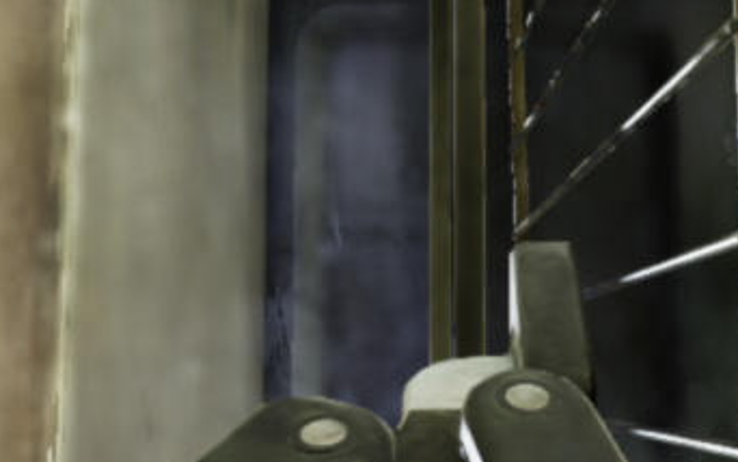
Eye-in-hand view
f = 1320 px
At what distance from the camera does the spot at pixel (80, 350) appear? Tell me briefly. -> About 17.1 centimetres.
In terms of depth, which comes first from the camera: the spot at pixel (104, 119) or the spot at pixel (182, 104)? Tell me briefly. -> The spot at pixel (104, 119), it seems.
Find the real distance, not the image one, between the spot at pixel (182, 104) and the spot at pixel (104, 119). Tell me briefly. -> They're about 7.1 centimetres apart.
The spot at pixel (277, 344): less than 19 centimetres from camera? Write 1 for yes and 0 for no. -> 0
